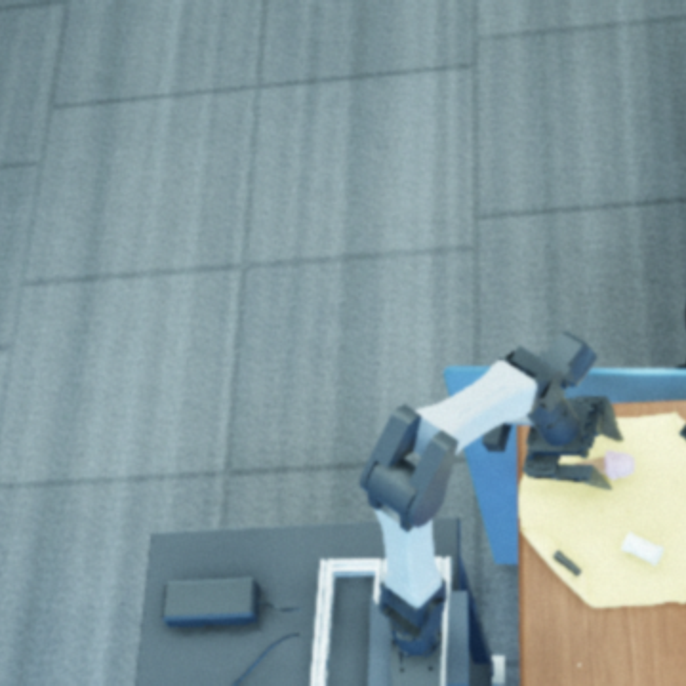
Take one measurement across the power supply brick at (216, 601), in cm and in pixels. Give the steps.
True size ≈ 14.2 cm
Edge pixels: (162, 604), (257, 600)
Size in pixels = √((257 − 162)² + (604 − 600)²) = 95 px
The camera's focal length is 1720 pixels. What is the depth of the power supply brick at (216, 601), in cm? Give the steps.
Depth = focal length × true size ÷ size in pixels = 1720 × 14.2 ÷ 95 = 257.1 cm
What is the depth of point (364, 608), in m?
2.502
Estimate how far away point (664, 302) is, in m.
3.431
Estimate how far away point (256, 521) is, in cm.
334.0
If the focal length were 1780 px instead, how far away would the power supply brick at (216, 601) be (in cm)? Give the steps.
Depth = focal length × true size ÷ size in pixels = 1780 × 14.2 ÷ 95 = 266.1 cm
